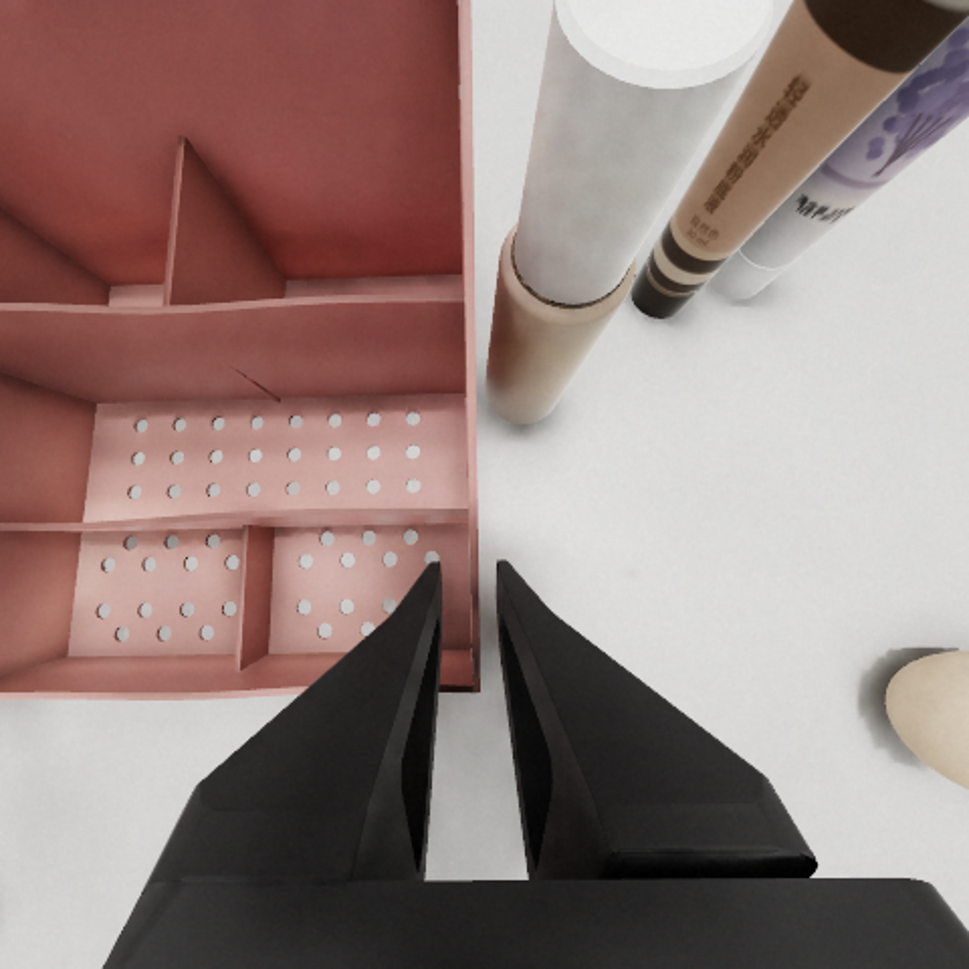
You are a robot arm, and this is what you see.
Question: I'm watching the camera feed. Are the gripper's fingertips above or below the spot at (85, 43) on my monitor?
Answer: below

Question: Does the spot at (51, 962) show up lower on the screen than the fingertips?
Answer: yes

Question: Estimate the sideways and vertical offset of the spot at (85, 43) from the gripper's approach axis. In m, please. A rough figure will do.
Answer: left by 0.09, then up by 0.12

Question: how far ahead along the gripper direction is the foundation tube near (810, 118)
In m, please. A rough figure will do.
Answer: 0.03

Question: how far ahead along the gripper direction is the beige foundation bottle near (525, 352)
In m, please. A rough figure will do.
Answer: 0.02

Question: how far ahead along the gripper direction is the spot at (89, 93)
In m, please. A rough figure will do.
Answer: 0.05

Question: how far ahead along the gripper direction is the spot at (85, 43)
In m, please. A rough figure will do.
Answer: 0.04

